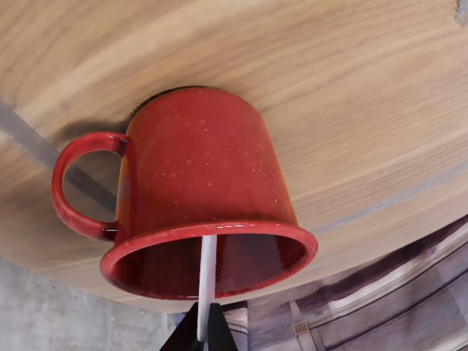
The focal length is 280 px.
move needed by the fingertips to reach the red cup near (187, 172), gripper frame
Report lengths in meters. Roughly is fine.
0.01 meters left, 0.06 meters up, 0.02 meters forward
